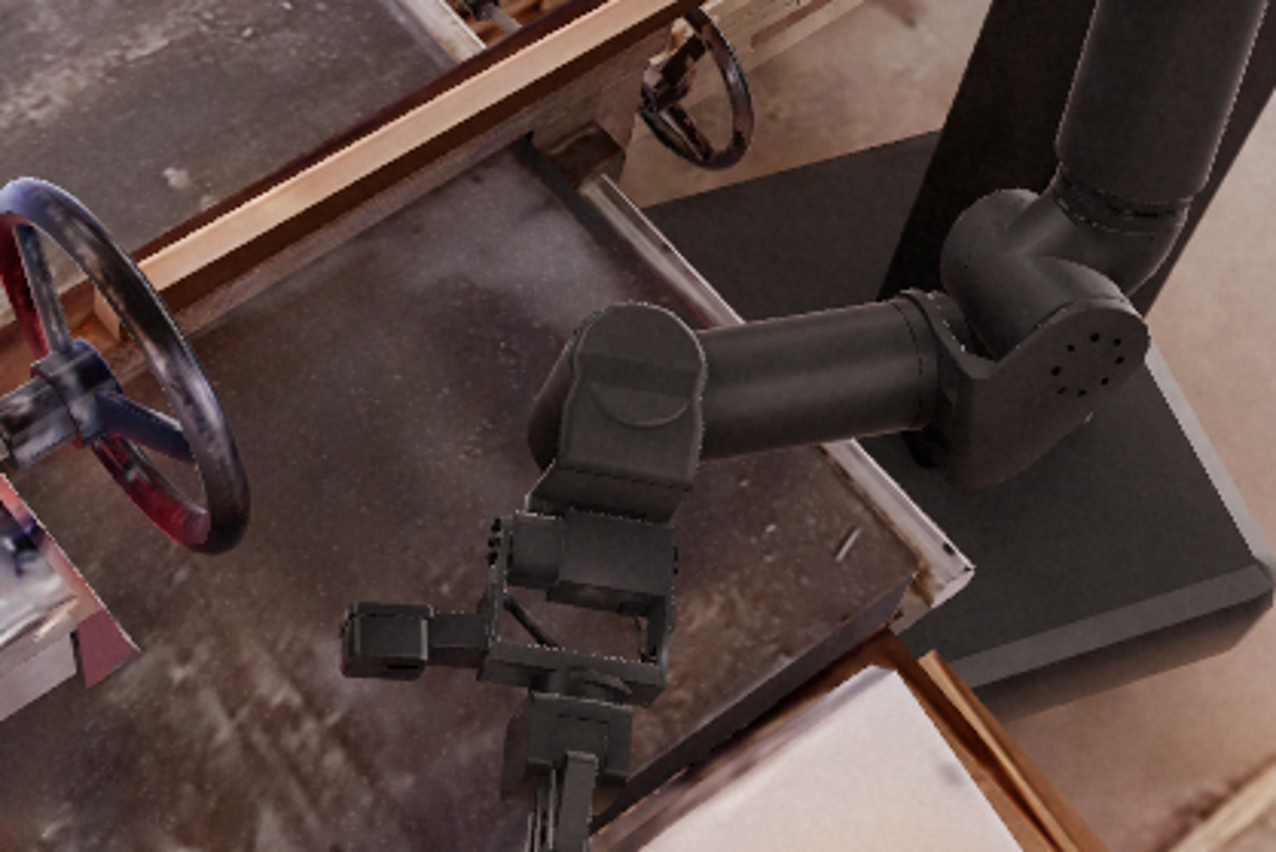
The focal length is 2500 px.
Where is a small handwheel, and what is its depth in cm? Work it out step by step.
Pixel: (670, 93)
Edge pixels: (664, 58), (750, 144)
Span in pixels = sqrt((750 - 664)^2 + (144 - 58)^2) = 122 px
Real span ≈ 8.7 cm
Distance = focal length * real span / span in pixels = 2500 * 8.7 / 122 = 178.3 cm
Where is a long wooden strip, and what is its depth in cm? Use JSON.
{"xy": [532, 77], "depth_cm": 161.4}
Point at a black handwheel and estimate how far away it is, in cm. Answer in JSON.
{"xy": [19, 432], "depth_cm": 129.7}
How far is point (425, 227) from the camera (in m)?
1.624
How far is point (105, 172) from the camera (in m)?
1.630
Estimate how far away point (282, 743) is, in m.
1.445
